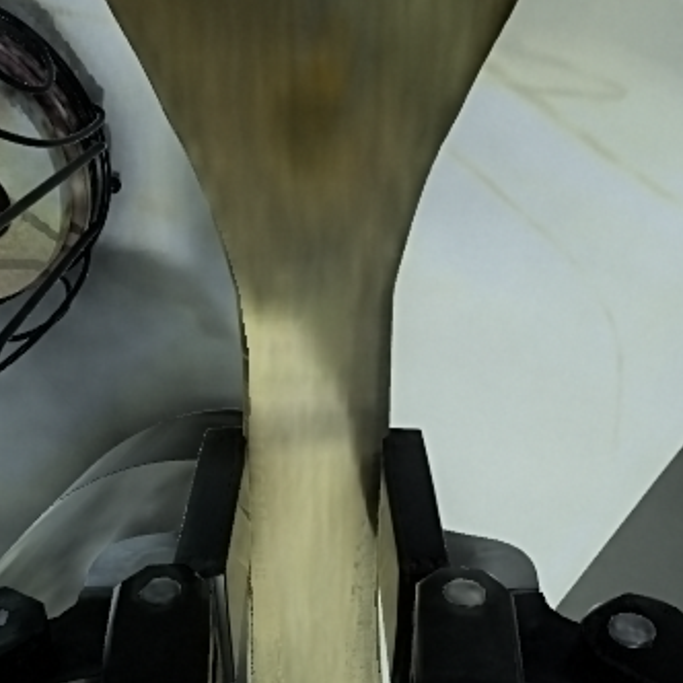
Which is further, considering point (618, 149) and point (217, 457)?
point (618, 149)

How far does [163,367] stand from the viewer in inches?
14.73

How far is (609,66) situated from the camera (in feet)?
0.911

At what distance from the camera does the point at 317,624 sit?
16.3 centimetres

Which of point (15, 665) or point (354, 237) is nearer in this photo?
point (15, 665)

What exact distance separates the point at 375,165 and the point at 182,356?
25.4 cm

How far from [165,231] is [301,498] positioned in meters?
0.208

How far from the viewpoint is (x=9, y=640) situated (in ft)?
0.339

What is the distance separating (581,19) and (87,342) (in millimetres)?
223

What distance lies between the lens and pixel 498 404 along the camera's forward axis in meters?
0.349

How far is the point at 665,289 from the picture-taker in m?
0.311

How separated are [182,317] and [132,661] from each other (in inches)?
10.46

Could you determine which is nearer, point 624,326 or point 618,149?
point 618,149

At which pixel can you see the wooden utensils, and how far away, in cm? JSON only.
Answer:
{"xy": [297, 19], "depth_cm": 11.7}

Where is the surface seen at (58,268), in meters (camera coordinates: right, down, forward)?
(-0.094, -0.024, 0.305)

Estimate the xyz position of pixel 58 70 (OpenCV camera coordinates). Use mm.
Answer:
(-97, -92, 315)

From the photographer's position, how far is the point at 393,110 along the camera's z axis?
123 mm

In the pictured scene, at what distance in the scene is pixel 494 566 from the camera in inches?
4.93
